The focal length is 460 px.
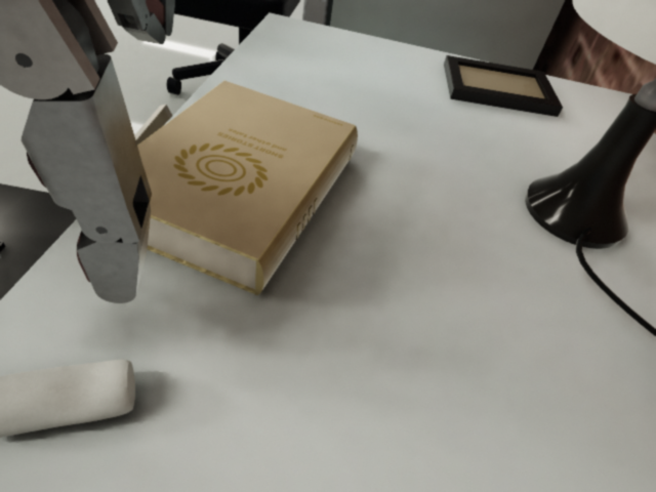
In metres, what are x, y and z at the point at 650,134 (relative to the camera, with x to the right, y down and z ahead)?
(0.283, -0.098, 0.402)

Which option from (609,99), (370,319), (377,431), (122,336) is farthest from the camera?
(609,99)

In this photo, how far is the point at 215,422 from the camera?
289mm

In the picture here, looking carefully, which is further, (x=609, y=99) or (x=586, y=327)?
(x=609, y=99)

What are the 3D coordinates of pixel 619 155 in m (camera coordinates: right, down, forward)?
(0.266, -0.083, 0.416)

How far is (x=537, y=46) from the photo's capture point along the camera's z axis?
3.399 feet

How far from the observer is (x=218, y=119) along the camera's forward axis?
446mm

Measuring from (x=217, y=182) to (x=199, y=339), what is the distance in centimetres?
13.1

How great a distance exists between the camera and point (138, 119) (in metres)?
1.76

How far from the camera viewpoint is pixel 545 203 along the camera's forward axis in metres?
0.47

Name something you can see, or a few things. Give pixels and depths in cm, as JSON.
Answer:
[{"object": "tan hardcover book", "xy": [234, 182], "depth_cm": 38.4}, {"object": "table lamp", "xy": [567, 207], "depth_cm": 45.1}]

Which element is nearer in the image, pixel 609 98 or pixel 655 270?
pixel 655 270

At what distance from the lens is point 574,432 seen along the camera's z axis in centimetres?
31.7

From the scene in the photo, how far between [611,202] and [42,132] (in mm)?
466

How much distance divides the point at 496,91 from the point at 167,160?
46.3 centimetres

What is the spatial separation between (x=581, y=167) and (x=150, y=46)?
87.97 inches

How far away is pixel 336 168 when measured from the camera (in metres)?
0.44

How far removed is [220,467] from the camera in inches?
10.70
